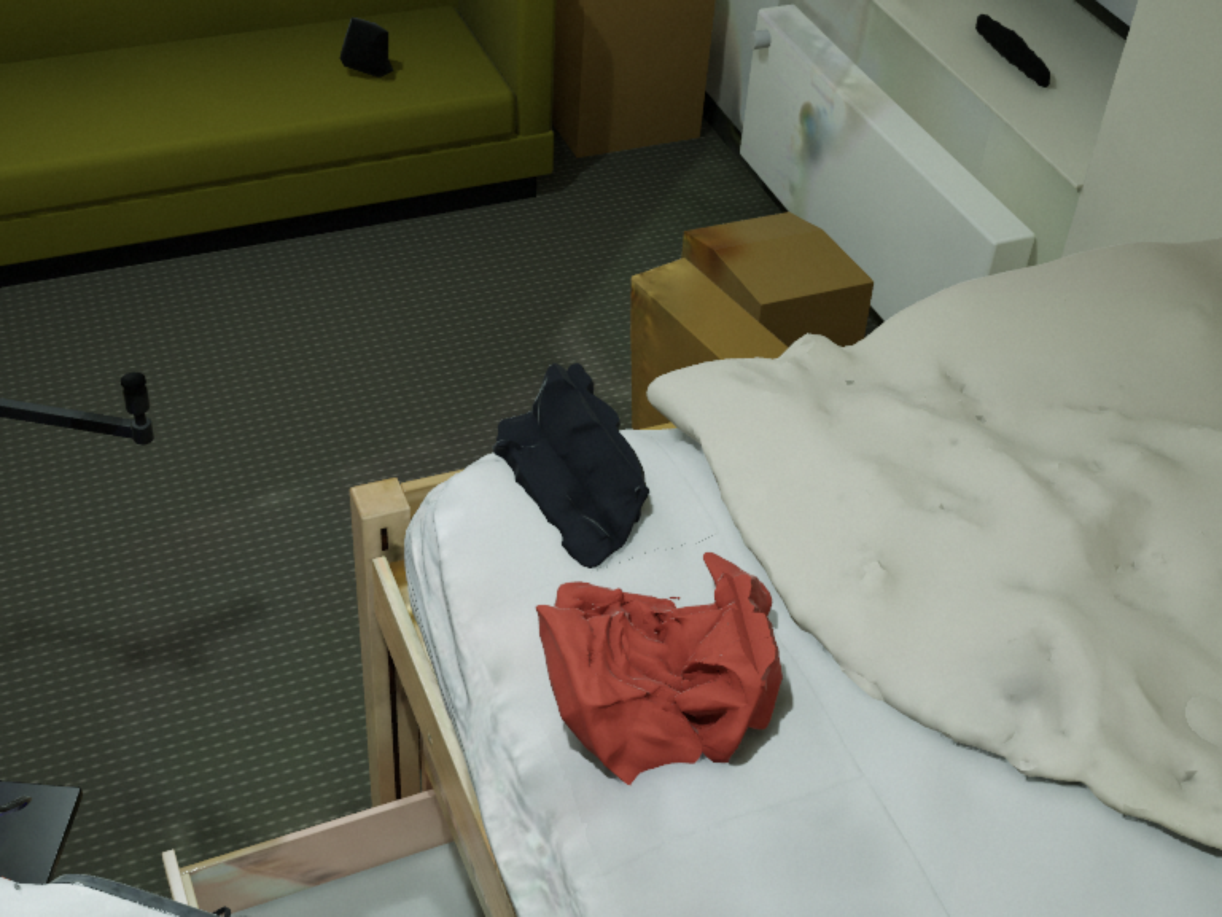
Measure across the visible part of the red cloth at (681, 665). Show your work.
True size ≈ 22.6 cm
Edge pixels: (554, 693), (777, 645)
Size in pixels = √((777 − 554)² + (693 − 645)²) = 228 px
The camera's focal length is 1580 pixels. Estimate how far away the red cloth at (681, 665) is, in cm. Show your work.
Distance from the camera = focal length × true size / size in pixels = 1580 × 22.6 / 228 = 156.6 cm
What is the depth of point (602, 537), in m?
1.761
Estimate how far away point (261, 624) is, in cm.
322.1
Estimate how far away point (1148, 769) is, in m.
1.557
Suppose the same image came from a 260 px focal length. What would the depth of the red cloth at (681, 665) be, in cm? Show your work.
Distance from the camera = focal length × true size / size in pixels = 260 × 22.6 / 228 = 25.8 cm
